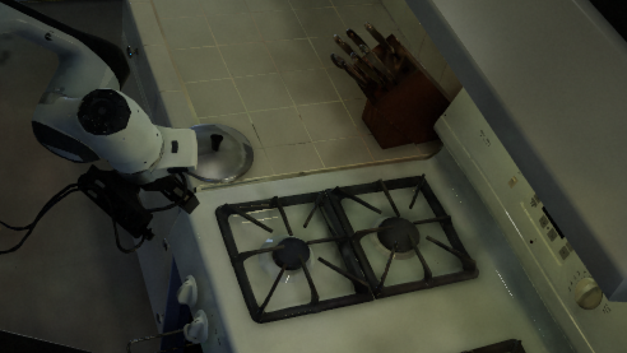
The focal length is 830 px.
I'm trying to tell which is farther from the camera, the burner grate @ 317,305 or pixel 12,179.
pixel 12,179
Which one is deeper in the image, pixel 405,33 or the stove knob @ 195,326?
pixel 405,33
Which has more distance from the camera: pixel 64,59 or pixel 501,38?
pixel 64,59
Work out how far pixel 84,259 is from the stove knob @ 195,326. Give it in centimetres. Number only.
118
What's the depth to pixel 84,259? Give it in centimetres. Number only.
254
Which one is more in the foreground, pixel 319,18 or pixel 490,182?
pixel 490,182
